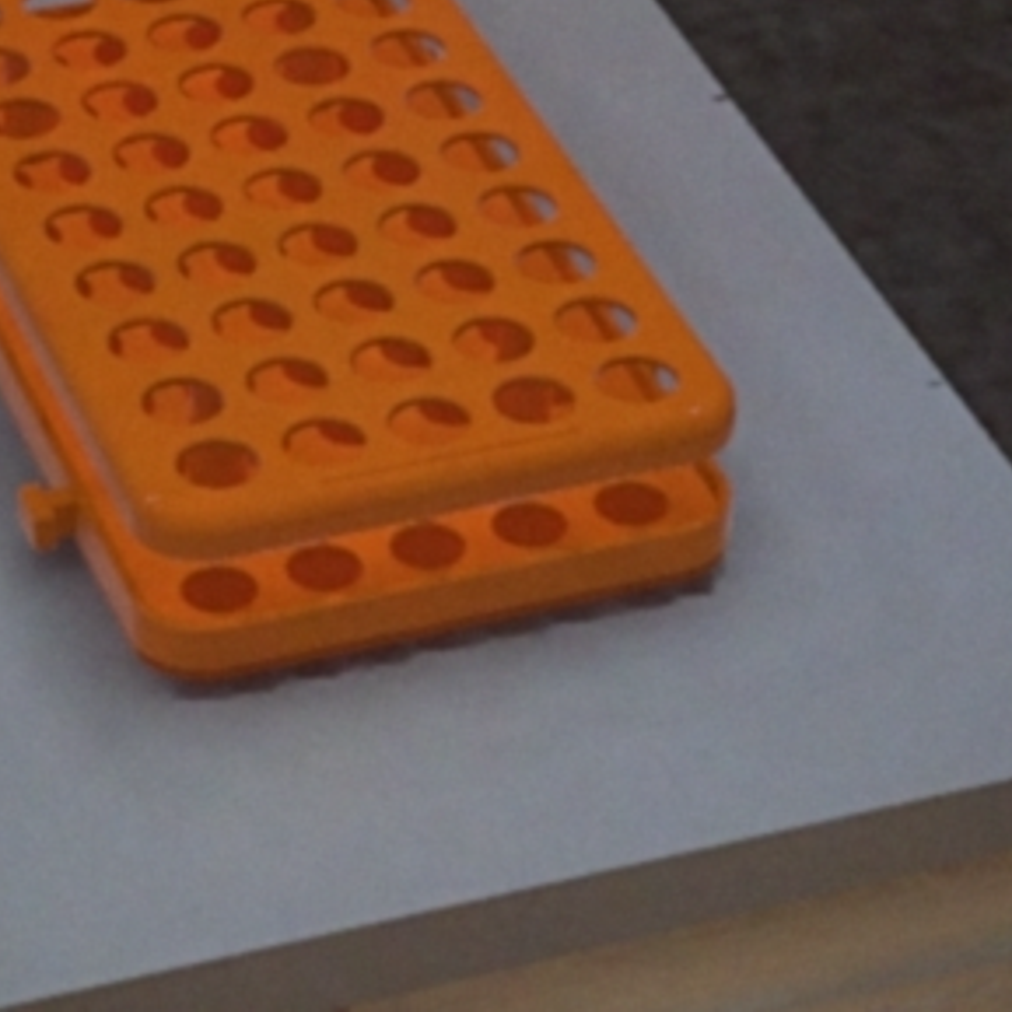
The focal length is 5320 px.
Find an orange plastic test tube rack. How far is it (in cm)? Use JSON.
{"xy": [243, 288], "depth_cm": 110.1}
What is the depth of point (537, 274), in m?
1.161
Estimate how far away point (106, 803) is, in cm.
103.2
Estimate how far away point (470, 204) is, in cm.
112.7
